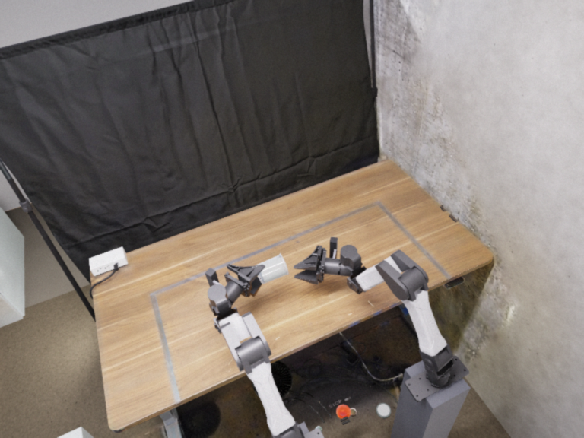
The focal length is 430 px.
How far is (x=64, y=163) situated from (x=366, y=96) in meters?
1.339

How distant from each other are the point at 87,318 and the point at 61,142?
1497 millimetres

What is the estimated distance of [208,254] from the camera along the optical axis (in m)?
1.806

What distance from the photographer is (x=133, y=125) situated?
5.454ft

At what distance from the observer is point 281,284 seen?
166.5cm

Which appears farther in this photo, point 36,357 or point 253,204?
point 36,357

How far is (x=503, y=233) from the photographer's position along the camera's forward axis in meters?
1.596

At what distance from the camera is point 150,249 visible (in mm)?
1857

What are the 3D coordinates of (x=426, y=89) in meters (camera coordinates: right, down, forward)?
(0.539, -0.521, 1.738)

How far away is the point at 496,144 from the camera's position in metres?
1.477

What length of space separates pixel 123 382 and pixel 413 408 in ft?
3.175

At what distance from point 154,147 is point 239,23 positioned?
23.27 inches

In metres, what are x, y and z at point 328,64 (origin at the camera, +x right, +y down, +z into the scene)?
(0.161, -0.677, 1.892)

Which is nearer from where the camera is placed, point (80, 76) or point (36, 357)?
point (80, 76)

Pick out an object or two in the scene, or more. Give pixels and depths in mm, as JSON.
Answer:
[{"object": "measuring cup", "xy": [272, 272], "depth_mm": 1432}, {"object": "white box", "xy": [115, 257], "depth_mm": 1775}]

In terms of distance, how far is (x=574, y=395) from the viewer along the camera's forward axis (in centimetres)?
152.8

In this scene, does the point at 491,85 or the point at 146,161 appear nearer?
the point at 491,85

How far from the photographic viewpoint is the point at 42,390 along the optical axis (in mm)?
2370
